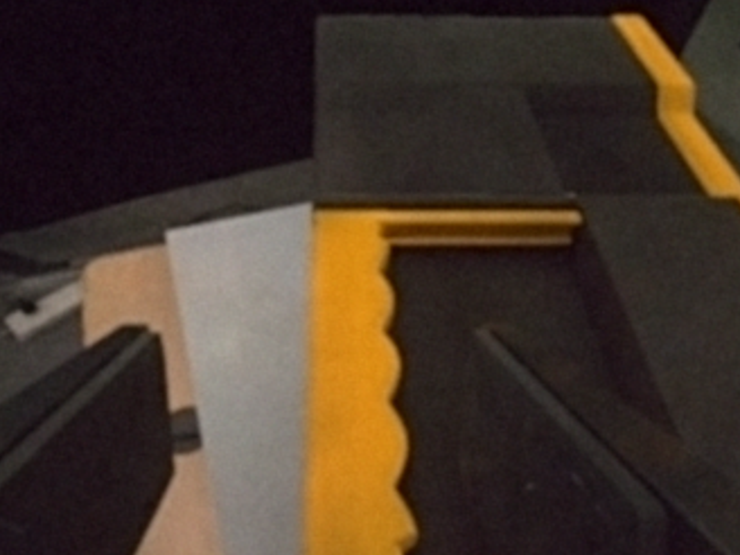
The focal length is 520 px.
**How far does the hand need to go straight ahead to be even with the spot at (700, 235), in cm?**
8.1

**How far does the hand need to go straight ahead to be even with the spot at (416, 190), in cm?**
10.4

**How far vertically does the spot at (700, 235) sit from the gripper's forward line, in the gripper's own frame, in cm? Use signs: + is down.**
-1.5

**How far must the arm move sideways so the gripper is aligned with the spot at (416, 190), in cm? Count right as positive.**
+3.1

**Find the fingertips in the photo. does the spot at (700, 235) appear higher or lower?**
higher

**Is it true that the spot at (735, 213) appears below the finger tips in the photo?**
no

